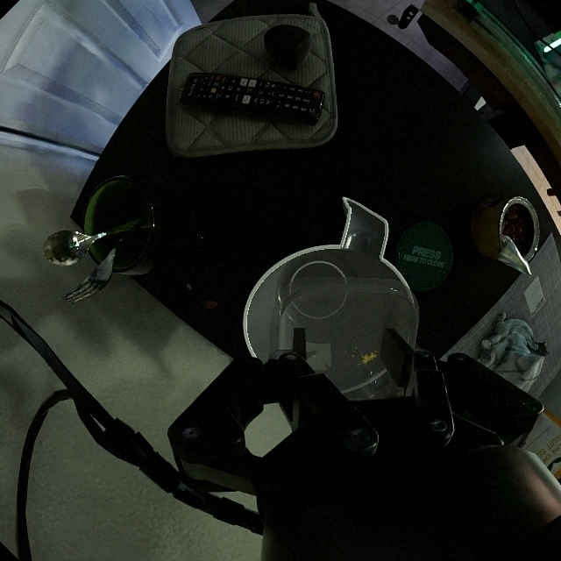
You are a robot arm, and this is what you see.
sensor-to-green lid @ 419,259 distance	0.294 meters
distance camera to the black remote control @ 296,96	0.233 meters
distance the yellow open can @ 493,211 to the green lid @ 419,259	0.117 meters
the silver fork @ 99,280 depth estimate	0.195 meters
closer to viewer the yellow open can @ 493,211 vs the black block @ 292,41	the black block
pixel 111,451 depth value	0.060 meters
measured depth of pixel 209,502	0.068 meters
